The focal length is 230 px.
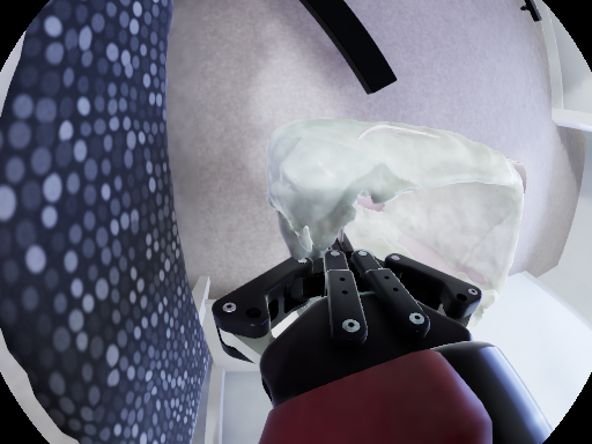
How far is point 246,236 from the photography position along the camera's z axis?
1.652 feet

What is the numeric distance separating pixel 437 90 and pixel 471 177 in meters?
0.496

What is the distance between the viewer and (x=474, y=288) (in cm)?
8.6

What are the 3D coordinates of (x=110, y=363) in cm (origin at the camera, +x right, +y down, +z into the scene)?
(-9.2, 7.0, 7.1)

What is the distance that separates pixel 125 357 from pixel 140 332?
0.023m

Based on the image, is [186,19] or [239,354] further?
[186,19]

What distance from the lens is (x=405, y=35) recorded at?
14.83 inches

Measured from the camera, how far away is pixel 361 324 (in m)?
0.068

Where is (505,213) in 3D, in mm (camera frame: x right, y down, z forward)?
(238, -10, 182)

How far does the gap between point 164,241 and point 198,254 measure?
0.377m

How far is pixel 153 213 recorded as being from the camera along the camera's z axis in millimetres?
137

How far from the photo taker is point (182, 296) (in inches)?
7.01

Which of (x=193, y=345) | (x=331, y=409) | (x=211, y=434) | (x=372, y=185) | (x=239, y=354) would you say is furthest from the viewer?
(x=211, y=434)

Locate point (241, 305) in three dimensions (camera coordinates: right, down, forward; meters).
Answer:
(-0.021, 0.032, 0.082)

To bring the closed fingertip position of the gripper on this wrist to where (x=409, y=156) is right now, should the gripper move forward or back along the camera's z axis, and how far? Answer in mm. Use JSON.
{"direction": "back", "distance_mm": 47}

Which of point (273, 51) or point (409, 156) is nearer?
point (409, 156)

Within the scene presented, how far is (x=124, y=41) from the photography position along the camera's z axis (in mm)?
74

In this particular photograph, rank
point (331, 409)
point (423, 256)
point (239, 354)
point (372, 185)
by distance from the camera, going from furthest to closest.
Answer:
point (423, 256), point (372, 185), point (239, 354), point (331, 409)

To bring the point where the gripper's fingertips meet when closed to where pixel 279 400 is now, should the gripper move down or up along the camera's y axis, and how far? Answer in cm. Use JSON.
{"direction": "down", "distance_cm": 3.4}

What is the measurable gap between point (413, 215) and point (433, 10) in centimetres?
58.8

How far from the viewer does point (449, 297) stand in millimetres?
85

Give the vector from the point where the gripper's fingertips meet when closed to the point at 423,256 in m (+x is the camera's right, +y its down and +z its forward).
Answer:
(0.157, 0.035, 0.124)

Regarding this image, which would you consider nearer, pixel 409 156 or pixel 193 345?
pixel 409 156

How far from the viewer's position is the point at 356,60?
0.326m

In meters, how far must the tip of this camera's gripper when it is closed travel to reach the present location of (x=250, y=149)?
0.335

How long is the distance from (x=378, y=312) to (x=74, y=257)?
129 mm

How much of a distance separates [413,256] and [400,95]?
14.83 inches
